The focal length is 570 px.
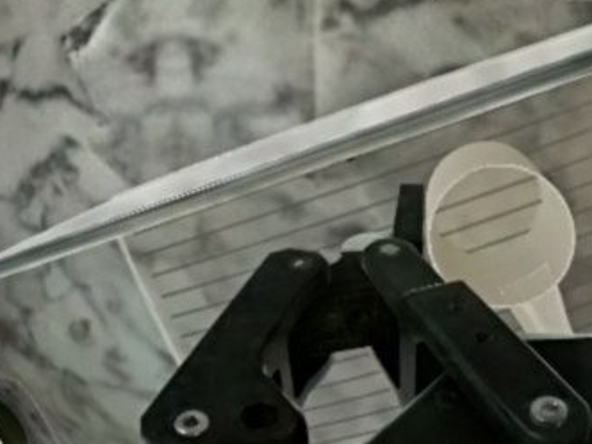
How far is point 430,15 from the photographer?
0.625 ft

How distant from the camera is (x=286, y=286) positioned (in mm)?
110

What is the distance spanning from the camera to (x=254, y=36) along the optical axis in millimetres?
206

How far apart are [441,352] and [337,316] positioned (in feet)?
0.117

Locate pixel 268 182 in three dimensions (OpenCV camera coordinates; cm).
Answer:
(-0.4, -0.6, 8.8)

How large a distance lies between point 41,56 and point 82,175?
5.5cm

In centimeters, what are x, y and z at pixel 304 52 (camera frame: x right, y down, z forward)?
(0.2, -6.2, 20.4)

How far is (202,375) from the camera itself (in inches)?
3.46

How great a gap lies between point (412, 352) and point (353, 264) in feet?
0.102

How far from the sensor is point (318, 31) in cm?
20.1

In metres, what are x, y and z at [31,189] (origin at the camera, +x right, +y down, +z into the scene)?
(-0.124, -0.011, 0.247)

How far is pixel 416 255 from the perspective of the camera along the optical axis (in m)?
0.115

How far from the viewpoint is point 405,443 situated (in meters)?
0.074

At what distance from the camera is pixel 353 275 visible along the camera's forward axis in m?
0.122

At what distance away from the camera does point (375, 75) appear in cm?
20.1
